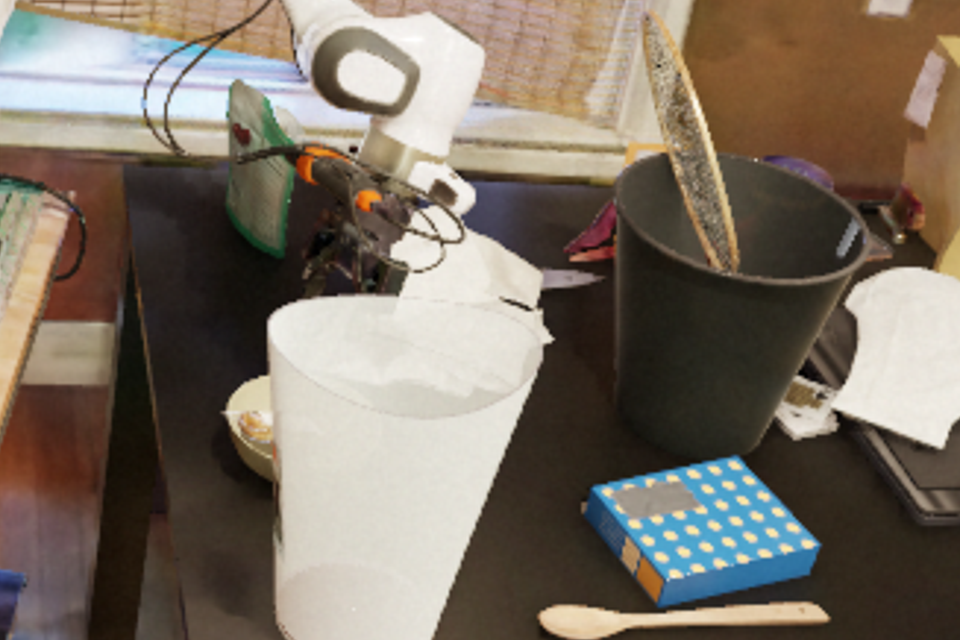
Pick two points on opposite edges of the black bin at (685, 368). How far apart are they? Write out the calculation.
Real size ≈ 23.1 cm
Opposite edges: (616, 306), (833, 306)
Apparent size = 833 - 616 = 217 px
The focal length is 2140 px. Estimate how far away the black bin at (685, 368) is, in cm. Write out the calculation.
Depth = focal length × real size / apparent size = 2140 × 23.1 / 217 = 227.8 cm
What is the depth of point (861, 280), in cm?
278.5
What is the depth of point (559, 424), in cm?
242.5
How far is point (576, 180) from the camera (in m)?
3.599
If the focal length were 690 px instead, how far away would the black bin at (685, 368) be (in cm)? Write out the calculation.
Depth = focal length × real size / apparent size = 690 × 23.1 / 217 = 73.5 cm
